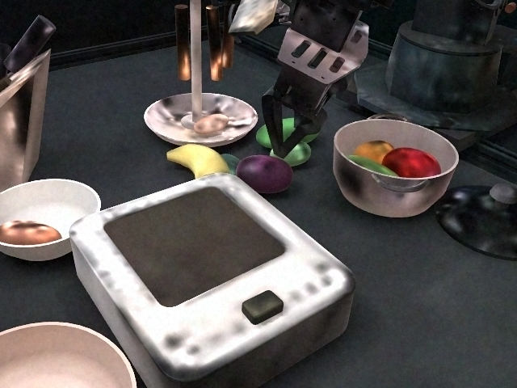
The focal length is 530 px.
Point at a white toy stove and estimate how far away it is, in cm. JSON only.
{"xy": [198, 305], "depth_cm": 35.4}
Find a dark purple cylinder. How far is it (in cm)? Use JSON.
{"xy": [37, 38], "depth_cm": 49.4}
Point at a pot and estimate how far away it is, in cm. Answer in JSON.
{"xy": [397, 202], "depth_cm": 50.0}
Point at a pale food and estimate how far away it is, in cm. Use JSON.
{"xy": [212, 124], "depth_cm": 63.3}
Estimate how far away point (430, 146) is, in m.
0.568
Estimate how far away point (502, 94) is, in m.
0.694
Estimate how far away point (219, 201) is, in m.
0.457
